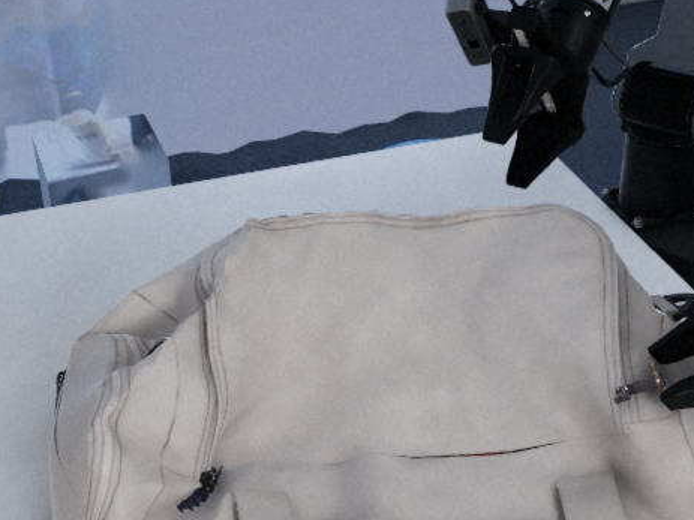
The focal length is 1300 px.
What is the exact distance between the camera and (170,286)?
97.2 centimetres

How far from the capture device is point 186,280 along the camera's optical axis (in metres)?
0.969

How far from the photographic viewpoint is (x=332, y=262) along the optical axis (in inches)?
38.97

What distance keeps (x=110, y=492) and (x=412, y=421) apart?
0.226 m

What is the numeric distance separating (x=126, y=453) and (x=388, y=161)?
2.418 feet

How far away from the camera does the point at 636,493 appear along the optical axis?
2.857ft

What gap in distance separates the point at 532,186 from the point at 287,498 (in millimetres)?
662

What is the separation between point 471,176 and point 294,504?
665 mm

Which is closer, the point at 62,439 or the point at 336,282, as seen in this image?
the point at 62,439

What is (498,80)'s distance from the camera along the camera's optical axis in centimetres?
97.8

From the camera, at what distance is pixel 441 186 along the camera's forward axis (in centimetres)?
145.0

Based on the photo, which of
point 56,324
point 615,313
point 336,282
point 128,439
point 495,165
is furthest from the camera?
point 495,165

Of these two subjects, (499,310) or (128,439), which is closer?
(128,439)

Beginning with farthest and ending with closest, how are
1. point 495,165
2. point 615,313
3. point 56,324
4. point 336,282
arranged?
1. point 495,165
2. point 56,324
3. point 336,282
4. point 615,313

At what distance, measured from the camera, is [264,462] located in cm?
90.7

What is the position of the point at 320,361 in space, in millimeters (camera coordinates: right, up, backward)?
(-20, -75, -953)

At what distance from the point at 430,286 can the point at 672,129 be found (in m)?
0.441

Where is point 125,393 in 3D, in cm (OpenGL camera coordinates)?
(-14.5, -8.7, -84.4)

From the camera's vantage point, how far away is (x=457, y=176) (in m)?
1.470

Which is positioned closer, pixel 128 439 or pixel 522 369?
pixel 128 439

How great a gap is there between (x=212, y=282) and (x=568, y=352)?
25.5 cm

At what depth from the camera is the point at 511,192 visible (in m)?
1.432

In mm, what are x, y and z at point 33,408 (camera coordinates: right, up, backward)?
(-273, -129, -1126)
